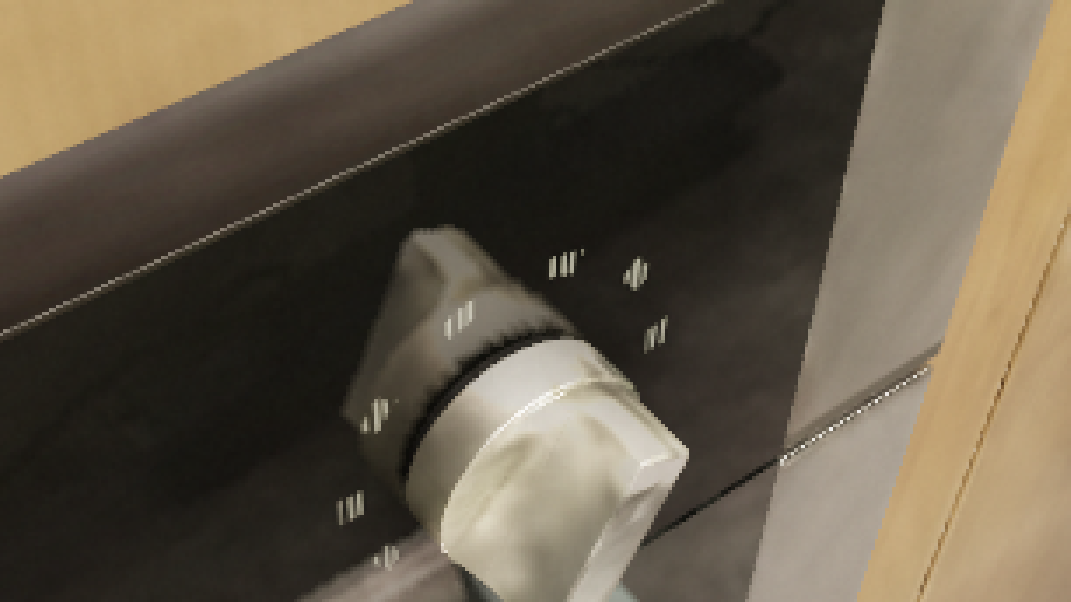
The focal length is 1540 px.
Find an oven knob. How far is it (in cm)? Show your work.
Position in the image: (561, 467)
Edge pixels: (455, 387), (629, 561)
Size in pixels = √((629 − 455)² + (561 − 387)²) = 246 px
Physical size ≈ 3.6 cm
Depth = focal length × physical size / size in pixels = 1540 × 3.6 / 246 = 22.5 cm
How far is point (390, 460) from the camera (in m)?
0.222
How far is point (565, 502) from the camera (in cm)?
21.7
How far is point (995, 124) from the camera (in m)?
0.269
